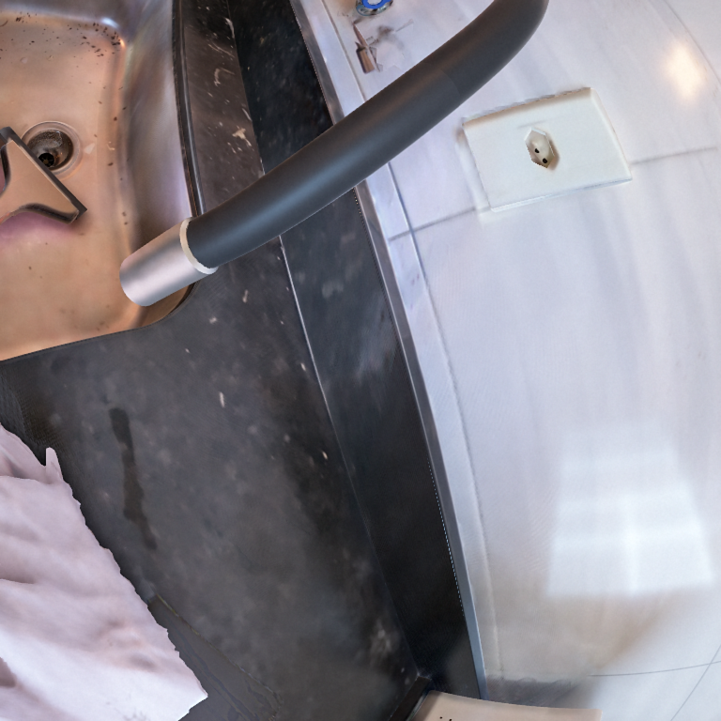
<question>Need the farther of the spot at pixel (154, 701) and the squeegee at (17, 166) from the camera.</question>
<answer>the squeegee at (17, 166)</answer>
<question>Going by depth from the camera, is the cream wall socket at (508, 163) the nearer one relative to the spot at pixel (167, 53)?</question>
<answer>yes</answer>
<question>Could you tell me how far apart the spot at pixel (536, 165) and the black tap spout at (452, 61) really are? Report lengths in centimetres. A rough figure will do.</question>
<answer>about 18 cm</answer>
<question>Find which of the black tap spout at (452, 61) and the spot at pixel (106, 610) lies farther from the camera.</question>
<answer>the spot at pixel (106, 610)</answer>
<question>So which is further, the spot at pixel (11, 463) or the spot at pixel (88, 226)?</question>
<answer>the spot at pixel (88, 226)</answer>
